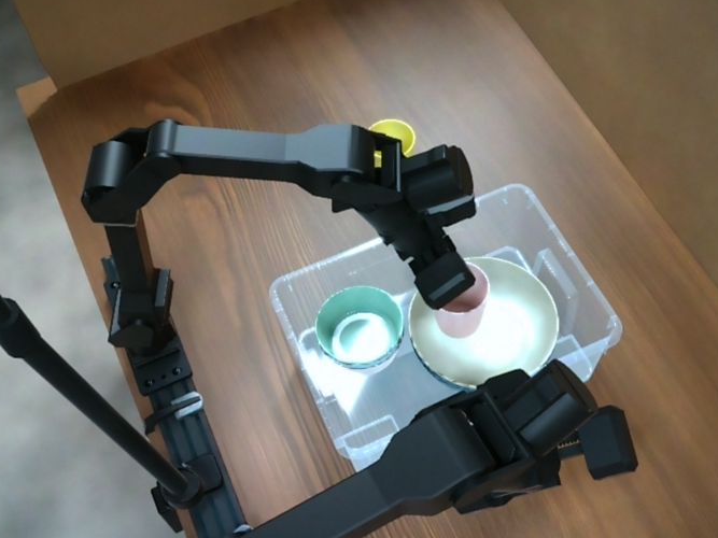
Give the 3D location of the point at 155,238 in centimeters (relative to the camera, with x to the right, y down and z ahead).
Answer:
(-31.3, -4.7, 147.7)

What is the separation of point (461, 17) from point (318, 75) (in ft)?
0.926

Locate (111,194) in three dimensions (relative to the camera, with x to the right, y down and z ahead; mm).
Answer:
(-251, -76, 977)

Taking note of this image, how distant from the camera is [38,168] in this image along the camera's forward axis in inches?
100.42

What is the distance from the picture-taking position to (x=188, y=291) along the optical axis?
142.0 centimetres

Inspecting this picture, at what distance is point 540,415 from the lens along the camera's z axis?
30.23 inches

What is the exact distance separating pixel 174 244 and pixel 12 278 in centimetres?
106.5

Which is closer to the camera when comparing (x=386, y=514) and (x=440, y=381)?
(x=386, y=514)

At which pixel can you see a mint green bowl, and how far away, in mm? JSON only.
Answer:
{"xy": [352, 313], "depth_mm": 1339}

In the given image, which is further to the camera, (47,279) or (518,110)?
(47,279)

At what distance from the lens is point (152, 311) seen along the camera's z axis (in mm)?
1200

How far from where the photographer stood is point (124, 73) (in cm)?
167.4

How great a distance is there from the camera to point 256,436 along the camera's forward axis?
128.6 cm

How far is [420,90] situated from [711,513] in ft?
2.673

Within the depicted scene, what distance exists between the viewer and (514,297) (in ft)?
4.363

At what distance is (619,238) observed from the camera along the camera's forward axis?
1.405m

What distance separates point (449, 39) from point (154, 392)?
31.43 inches

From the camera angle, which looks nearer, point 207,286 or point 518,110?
point 207,286
